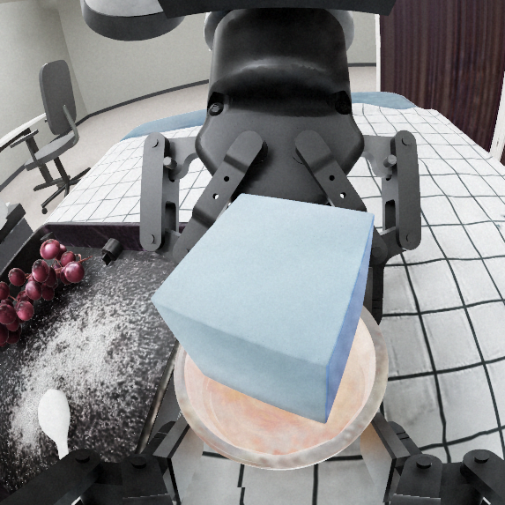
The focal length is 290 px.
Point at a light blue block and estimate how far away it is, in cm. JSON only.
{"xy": [272, 285], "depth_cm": 6.9}
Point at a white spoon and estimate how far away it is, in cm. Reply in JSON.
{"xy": [56, 416], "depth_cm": 12.6}
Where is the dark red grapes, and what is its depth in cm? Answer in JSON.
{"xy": [22, 307], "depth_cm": 17.5}
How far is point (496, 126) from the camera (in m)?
0.64
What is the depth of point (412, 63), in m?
0.80
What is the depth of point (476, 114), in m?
0.69
